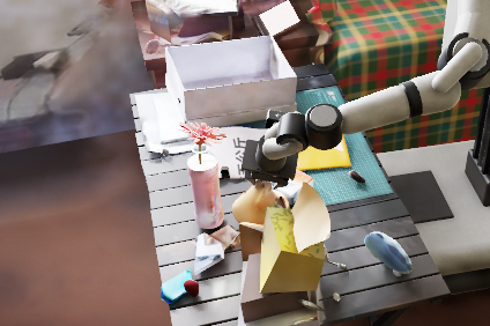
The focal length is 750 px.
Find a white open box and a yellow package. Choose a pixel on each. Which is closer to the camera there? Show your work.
White open box: pixel (213, 93), depth ≈ 174.9 cm
Yellow package: pixel (304, 250), depth ≈ 131.6 cm
Compare the depths: 131.6 < 174.9
Closer to the camera: yellow package
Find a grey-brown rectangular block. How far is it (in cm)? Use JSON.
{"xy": [258, 306], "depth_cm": 134.8}
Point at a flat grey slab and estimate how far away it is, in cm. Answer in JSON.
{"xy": [291, 321], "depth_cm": 136.9}
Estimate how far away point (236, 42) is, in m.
1.908
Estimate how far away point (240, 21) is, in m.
2.182
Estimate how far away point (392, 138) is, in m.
2.444
